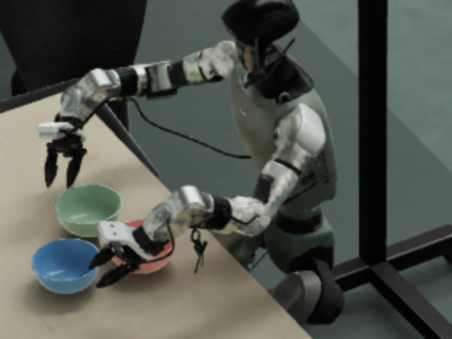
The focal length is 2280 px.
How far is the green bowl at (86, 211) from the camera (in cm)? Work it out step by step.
Physical span ≈ 12.8 cm
Edges: (55, 210), (120, 210)
Apparent span = 120 − 55 = 65 px
Depth = focal length × physical span ÷ apparent span = 2280 × 12.8 ÷ 65 = 449.0 cm
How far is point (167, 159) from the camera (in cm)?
600.7
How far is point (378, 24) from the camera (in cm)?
499.7
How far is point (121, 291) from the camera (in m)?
4.345
